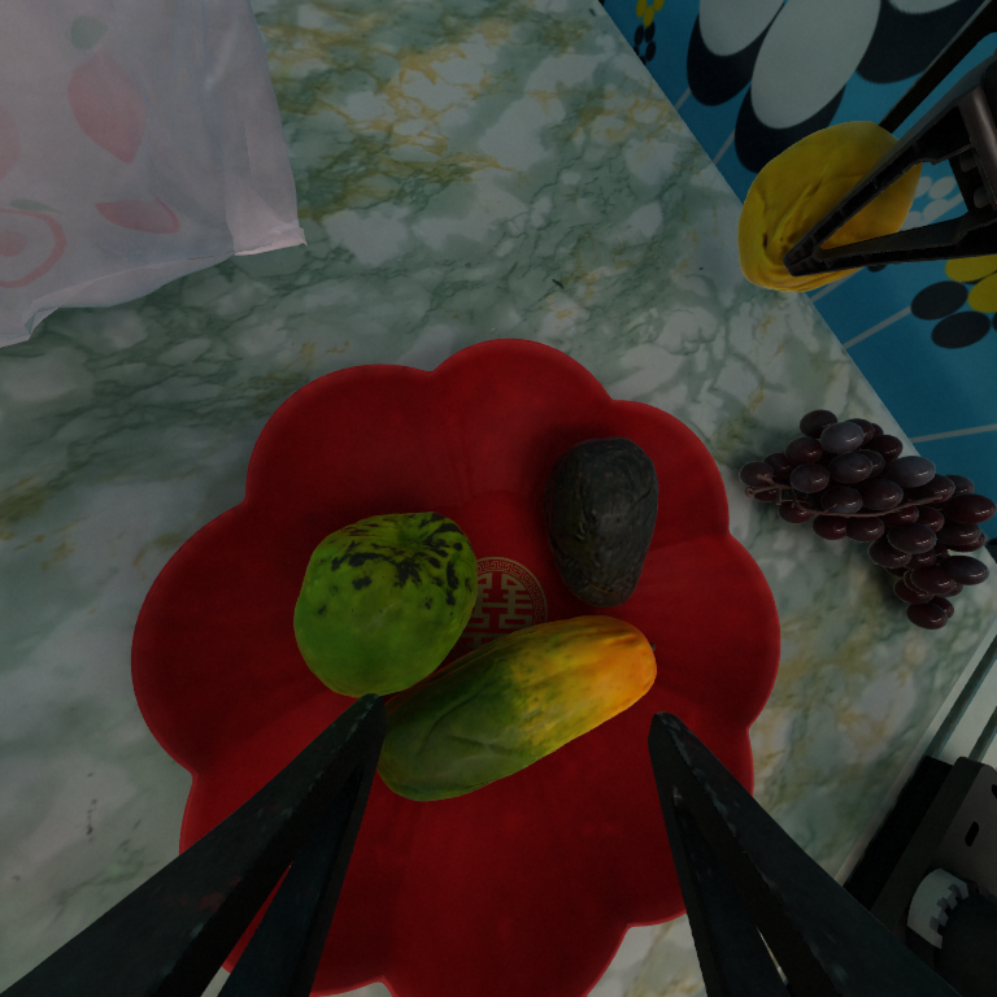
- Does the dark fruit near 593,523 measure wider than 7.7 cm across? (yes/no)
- no
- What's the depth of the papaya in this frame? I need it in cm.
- 12 cm
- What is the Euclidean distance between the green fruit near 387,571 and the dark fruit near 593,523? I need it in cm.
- 9 cm
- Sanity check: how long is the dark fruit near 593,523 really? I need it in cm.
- 8 cm
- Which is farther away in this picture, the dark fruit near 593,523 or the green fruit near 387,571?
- the dark fruit
